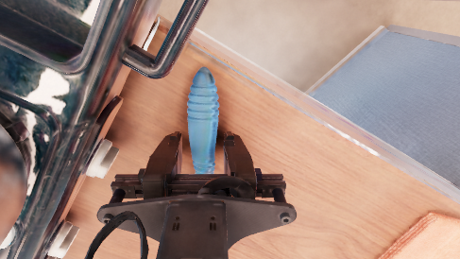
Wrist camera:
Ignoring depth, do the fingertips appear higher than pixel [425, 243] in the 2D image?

Yes.

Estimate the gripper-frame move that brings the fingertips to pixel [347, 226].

12.9 cm right, 8.8 cm down, 0.6 cm forward.

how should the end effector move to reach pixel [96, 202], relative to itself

9.2 cm left, 6.0 cm down, 0.6 cm forward.

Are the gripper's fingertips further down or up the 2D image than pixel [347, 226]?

Up.

